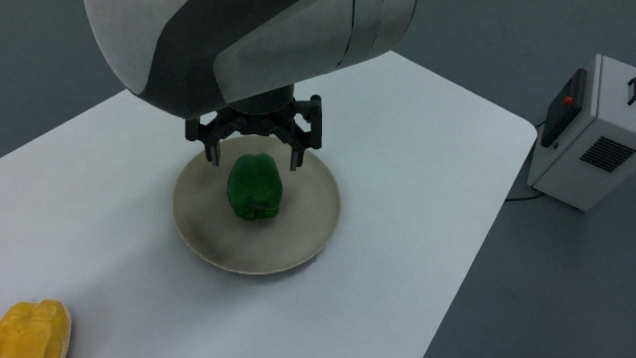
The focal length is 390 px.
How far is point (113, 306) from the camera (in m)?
0.445
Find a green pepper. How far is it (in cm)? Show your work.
Position in the image: (248, 199)
Edge pixels: (254, 154), (254, 220)
Size in pixels = 220 − 154 = 66 px
Real size ≈ 9.0 cm
Depth = focal length × real size ÷ size in pixels = 390 × 9.0 ÷ 66 = 53.2 cm
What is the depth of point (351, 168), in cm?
61.6
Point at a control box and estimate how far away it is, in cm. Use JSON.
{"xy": [596, 121], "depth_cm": 139.4}
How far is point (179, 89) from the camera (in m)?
0.171
